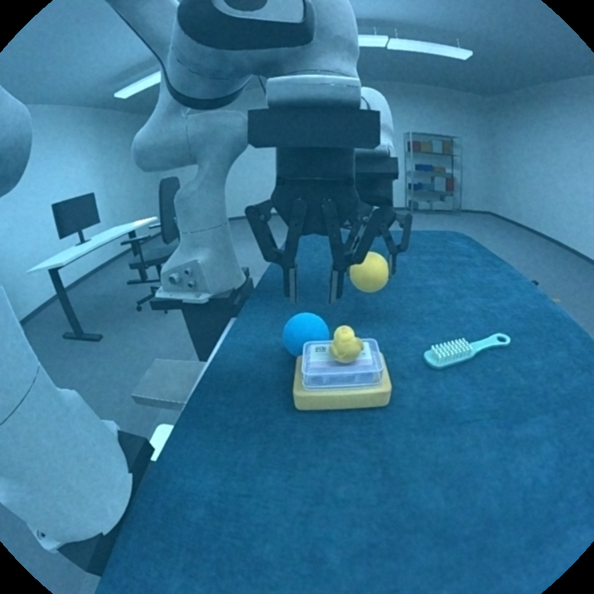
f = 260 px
**Question:** does the yellow duck located at (348, 343) sit closer to the lens than the yellow ball located at (364, 280) does
Yes or no?
**Answer:** yes

**Question:** does the spot at pixel (317, 550) sit closer to the lens than the clear plastic box located at (326, 377) does
Yes or no?
**Answer:** yes

**Question:** does the yellow sponge located at (310, 400) sit closer to the lens than the spot at pixel (458, 517) does
Yes or no?
**Answer:** no

**Question:** does the spot at pixel (320, 428) sit closer to the lens than the spot at pixel (336, 24) does
Yes or no?
**Answer:** no

**Question:** does the spot at pixel (319, 126) sit closer to the lens than the spot at pixel (87, 385) does
Yes or no?
**Answer:** yes

